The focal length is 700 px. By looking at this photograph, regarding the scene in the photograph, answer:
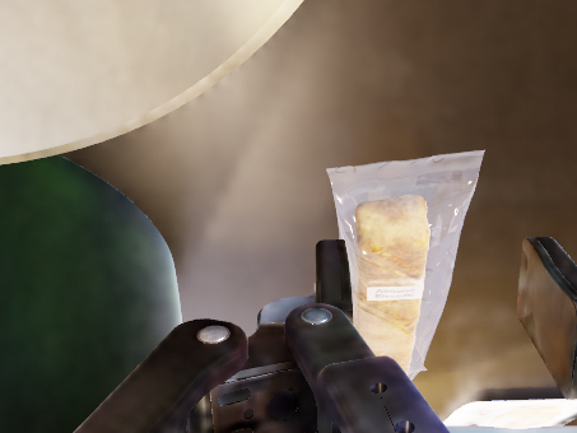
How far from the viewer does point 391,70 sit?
0.194 meters

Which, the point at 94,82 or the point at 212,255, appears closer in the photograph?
the point at 94,82

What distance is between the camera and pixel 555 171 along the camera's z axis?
0.764 feet

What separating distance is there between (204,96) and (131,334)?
7.2cm

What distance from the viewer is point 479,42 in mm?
186

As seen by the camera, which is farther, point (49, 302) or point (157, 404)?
point (49, 302)

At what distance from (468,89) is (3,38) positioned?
12.7 centimetres

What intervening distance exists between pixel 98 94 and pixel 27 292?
78 mm

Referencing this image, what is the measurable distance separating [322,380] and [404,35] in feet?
0.362

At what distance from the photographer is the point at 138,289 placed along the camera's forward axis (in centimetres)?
21.8

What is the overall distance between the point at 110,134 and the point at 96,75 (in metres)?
0.011

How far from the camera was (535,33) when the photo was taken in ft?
0.603

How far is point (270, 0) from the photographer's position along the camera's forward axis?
0.102 m

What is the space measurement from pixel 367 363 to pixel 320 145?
0.124 meters

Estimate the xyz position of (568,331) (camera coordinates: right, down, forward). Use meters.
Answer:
(0.055, 0.023, 0.138)

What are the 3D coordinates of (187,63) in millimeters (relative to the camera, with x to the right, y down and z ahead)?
(-16, -25, 114)

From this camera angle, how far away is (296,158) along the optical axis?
22.5 centimetres

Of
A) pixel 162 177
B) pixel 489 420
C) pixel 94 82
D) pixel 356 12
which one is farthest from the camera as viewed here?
pixel 489 420

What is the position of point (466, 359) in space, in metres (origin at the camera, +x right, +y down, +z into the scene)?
(0.092, 0.074, 0.361)

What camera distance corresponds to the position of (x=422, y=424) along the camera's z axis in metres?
0.090

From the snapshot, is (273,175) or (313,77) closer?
(313,77)

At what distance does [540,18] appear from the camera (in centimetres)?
18.0

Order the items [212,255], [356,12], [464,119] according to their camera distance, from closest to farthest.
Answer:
[356,12]
[464,119]
[212,255]
